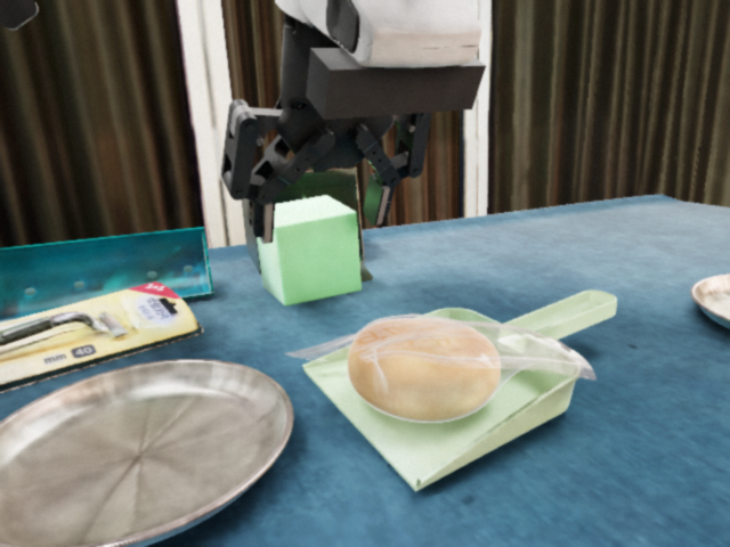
the packaged razor located at (108,326) depth: 374 mm
the green block located at (301,245) camera depth: 424 mm
distance from camera to the surface at (559,66): 876 mm
